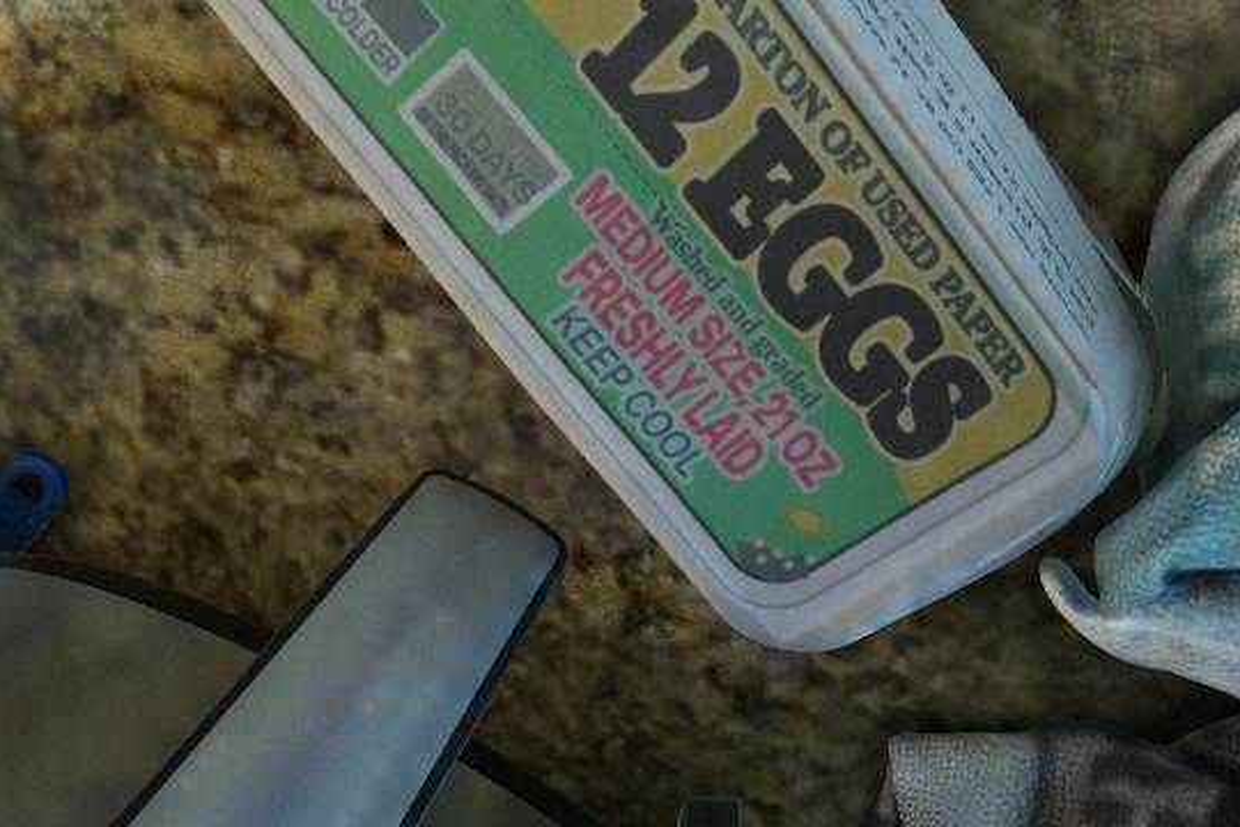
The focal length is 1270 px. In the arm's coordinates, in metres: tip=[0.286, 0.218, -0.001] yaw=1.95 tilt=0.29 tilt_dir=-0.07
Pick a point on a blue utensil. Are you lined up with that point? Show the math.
Blue utensil: pixel (26, 518)
Where the gripper would land: (966, 569)
Gap right in the picture ≈ -0.242 m
Gap up in the picture ≈ -0.049 m, ignoring height (the point only appears above the landing spot because of the viewpoint)
Picture right, in the arm's axes = (cos(yaw), sin(yaw)) = (cos(1.95), sin(1.95)) = (-0.370, 0.929)
Picture up, in the arm's axes = (-sin(yaw), cos(yaw)) = (-0.929, -0.370)
Move = gap right × picture right + gap up × picture up = -0.242 × (-0.370, 0.929) + (-0.049) × (-0.929, -0.370) = (0.135, -0.207) m
Target = tip + move = (0.286, 0.218) + (0.135, -0.207) = (0.421, 0.011) m
Length of the move = √(0.135² + (-0.207)²) = 0.247 m
Lined up (within 0.02 m)? 0.247 ≥ 0.02, so no
